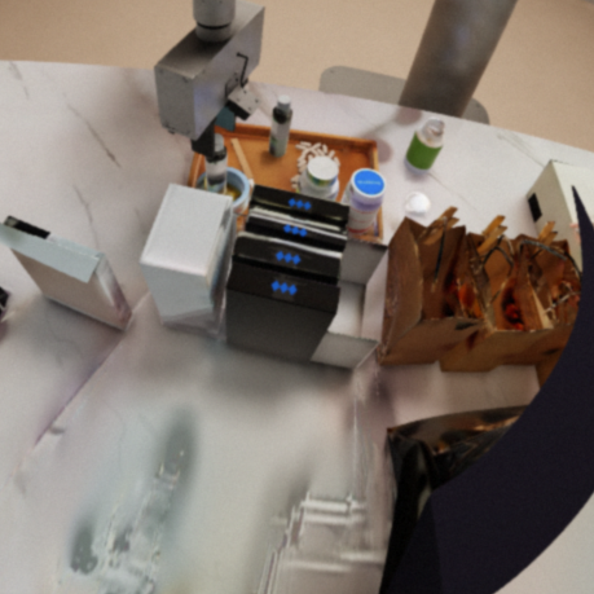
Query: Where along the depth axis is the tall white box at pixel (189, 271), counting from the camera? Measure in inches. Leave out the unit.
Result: 16.1
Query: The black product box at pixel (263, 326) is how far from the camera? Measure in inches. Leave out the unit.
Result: 19.3
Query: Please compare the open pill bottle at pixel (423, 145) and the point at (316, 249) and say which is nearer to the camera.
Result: point at (316, 249)
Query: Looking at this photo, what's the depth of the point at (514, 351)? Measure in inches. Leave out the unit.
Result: 20.5
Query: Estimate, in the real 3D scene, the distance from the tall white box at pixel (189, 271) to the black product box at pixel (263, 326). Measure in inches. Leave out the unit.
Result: 4.5
